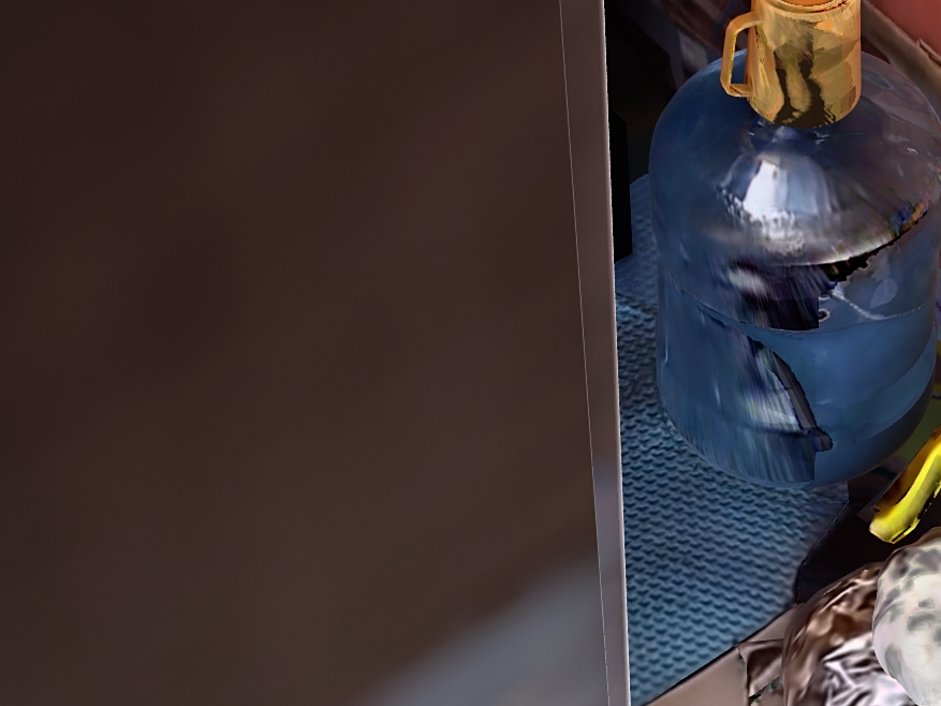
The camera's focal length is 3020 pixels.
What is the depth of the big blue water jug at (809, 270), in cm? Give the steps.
Real span: about 25.1 cm
Edges: (656, 277), (937, 265)
Span in the image = sqrt((937 - 656)^2 + (277 - 265)^2) = 281 px
Depth = focal length * real span / span in the image = 3020 * 25.1 / 281 = 269.8 cm
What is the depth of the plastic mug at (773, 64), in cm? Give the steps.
Real span: about 11.8 cm
Edges: (721, 64), (860, 64)
Span in the image = 860 - 721 = 139 px
Depth = focal length * real span / span in the image = 3020 * 11.8 / 139 = 256.4 cm
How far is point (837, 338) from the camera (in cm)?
266.4
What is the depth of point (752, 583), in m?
2.781
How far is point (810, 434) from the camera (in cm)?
276.0
